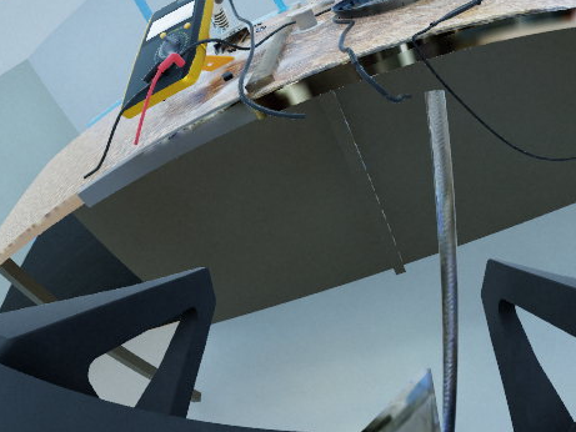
the depth at the power cord at <279, 112>? Tell me briefly.

Depth: 0.362 meters.

the depth at the yellow multimeter at <181, 33>? Tell me briefly.

Depth: 0.468 meters.

the depth at point <193, 296>? Tell me briefly.

Depth: 0.100 meters.

the depth at point <185, 25>? Tell me briefly.

Depth: 0.465 meters.

